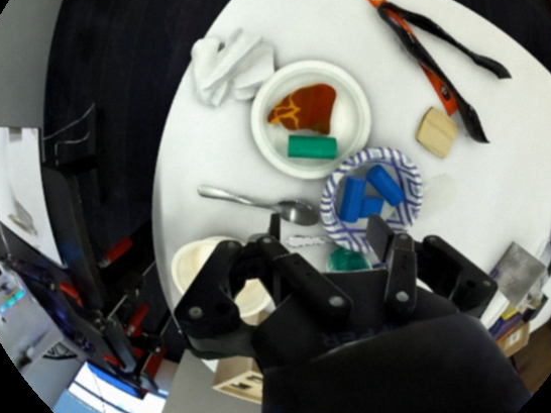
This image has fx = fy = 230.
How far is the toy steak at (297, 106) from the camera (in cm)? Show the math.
Real size: about 7.0 cm
Edges: (276, 104), (331, 110)
Size in the image = sqrt((331 - 276)^2 + (110 - 104)^2) = 55 px
Depth = focal length * real size / size in the image = 230 * 7.0 / 55 = 29.3 cm
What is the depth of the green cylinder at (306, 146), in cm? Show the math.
Real size: about 5.9 cm
Edges: (288, 146), (337, 148)
Size in the image = sqrt((337 - 288)^2 + (148 - 146)^2) = 49 px
Depth = focal length * real size / size in the image = 230 * 5.9 / 49 = 27.7 cm
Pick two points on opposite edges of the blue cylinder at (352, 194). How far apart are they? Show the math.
Real size: about 6.2 cm
Edges: (347, 221), (357, 176)
Size in the image = sqrt((357 - 347)^2 + (221 - 176)^2) = 46 px
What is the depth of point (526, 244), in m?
0.359
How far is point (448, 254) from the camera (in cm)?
9.5
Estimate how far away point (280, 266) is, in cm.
9.1
